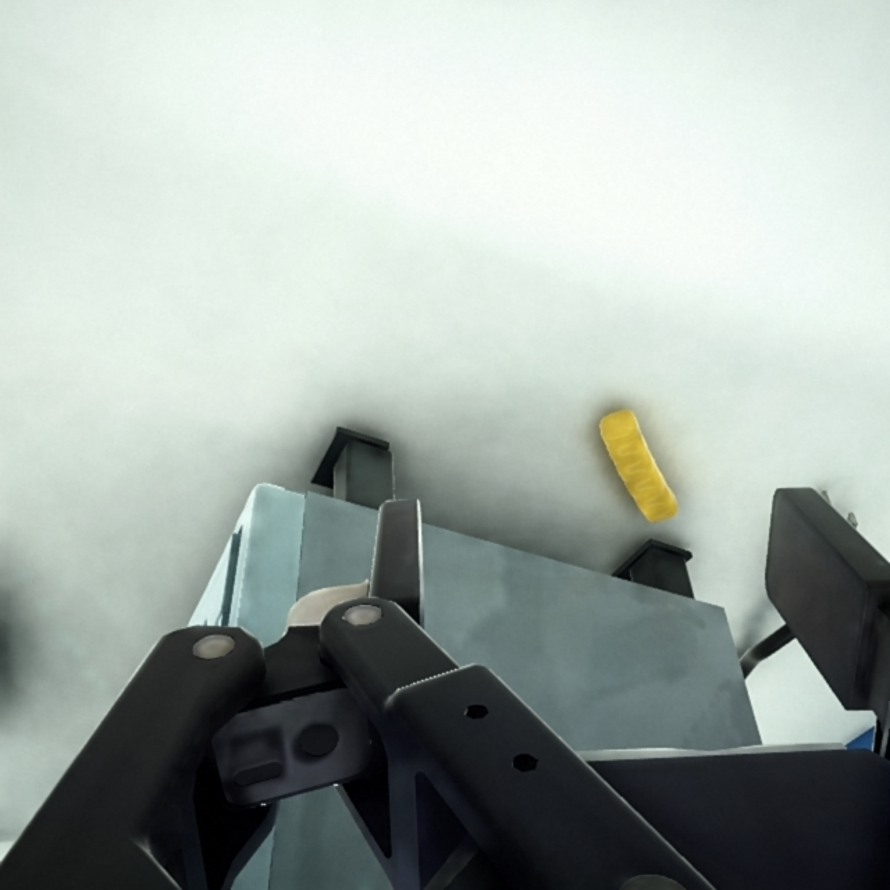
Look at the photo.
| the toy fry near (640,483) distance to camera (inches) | 12.7 |
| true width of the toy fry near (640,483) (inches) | 0.5 |
